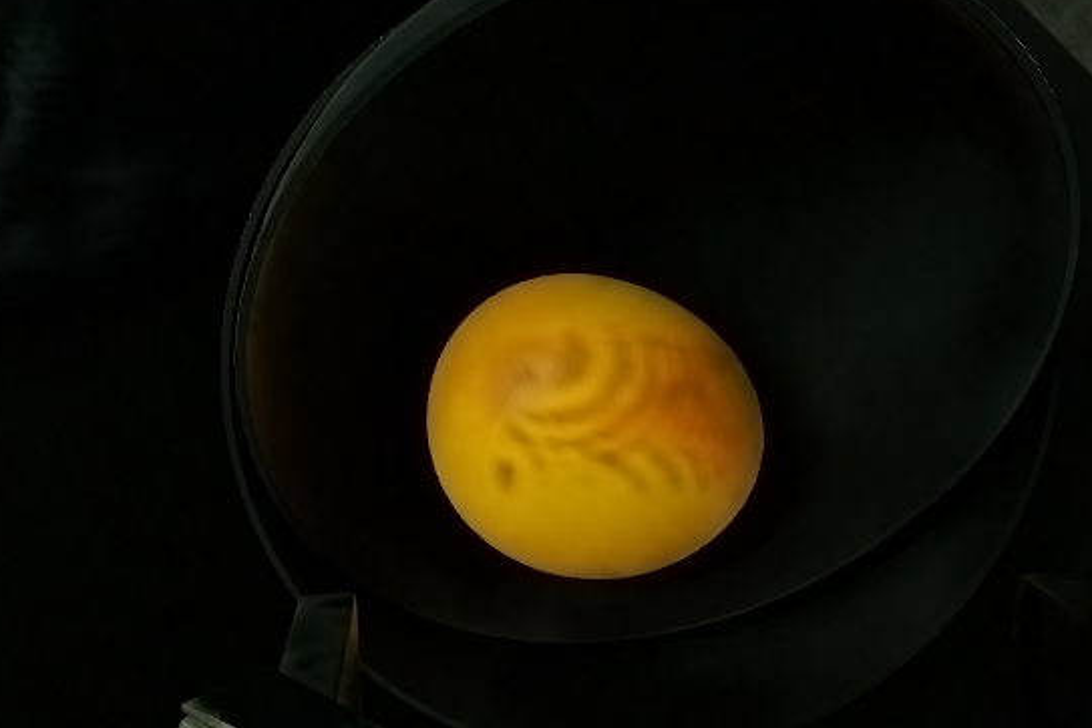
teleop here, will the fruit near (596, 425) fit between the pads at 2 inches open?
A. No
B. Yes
A.
